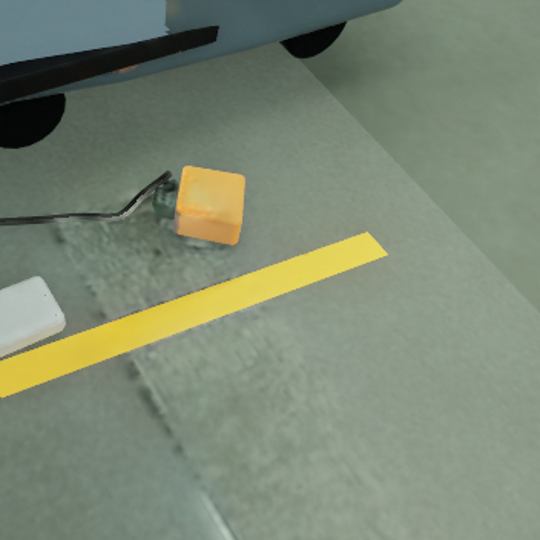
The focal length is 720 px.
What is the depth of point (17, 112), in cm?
91.7
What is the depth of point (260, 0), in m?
0.900
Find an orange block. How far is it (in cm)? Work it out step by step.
Location: (217, 198)
Endpoints: (153, 196), (242, 210)
Size in pixels = sqrt((242 - 153)**2 + (210 - 196)**2) = 90 px
True size ~ 11.5 cm
Depth = focal length * true size / size in pixels = 720 * 11.5 / 90 = 92.0 cm
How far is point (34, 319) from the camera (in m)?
0.794
